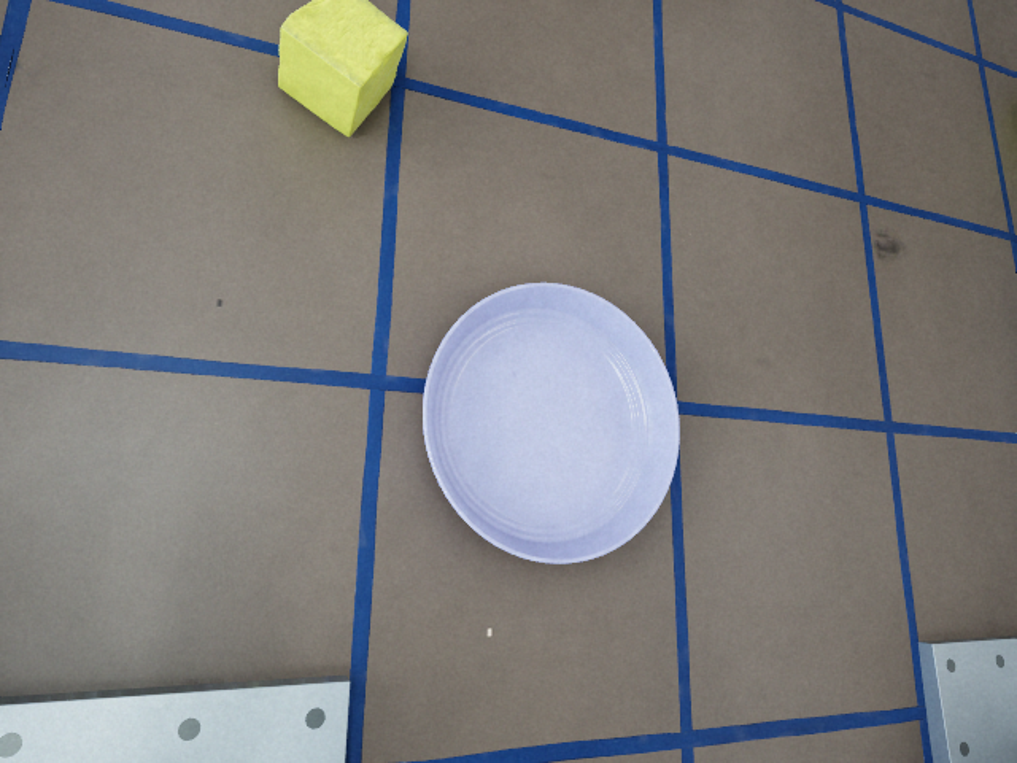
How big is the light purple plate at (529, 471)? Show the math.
Real size: about 19.8 cm
Opposite edges: (551, 282), (551, 562)
Size in the image = 562 - 282 = 280 px
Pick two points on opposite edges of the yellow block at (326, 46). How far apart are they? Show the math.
Real size: about 8.6 cm
Opposite edges: (288, 17), (387, 92)
Size in the image = sqrt((387 - 288)^2 + (92 - 17)^2) = 124 px
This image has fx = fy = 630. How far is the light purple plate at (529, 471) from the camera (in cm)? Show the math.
Depth = focal length * real size / size in the image = 630 * 19.8 / 280 = 44.5 cm
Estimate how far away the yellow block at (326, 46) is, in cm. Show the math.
Depth = focal length * real size / size in the image = 630 * 8.6 / 124 = 43.7 cm
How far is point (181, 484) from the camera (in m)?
0.377
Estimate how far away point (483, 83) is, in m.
0.514
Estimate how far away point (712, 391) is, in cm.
53.3
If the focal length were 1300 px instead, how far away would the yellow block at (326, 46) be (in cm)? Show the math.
Depth = focal length * real size / size in the image = 1300 * 8.6 / 124 = 90.2 cm
